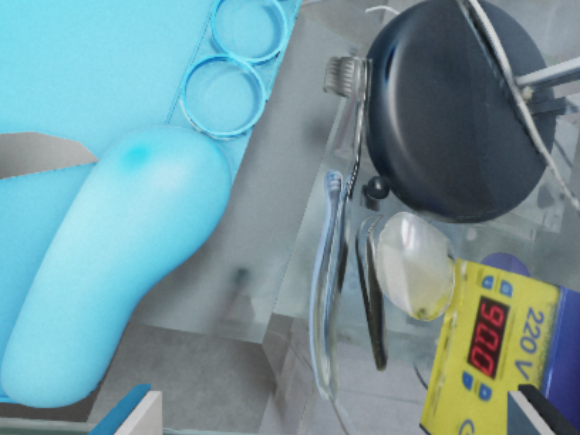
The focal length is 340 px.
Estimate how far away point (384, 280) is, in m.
0.19
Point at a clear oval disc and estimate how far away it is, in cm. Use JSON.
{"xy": [430, 289], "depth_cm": 20.3}
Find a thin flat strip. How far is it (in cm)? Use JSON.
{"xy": [43, 157], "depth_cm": 14.1}
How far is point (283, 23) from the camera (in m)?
0.18
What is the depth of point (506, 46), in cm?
21.9
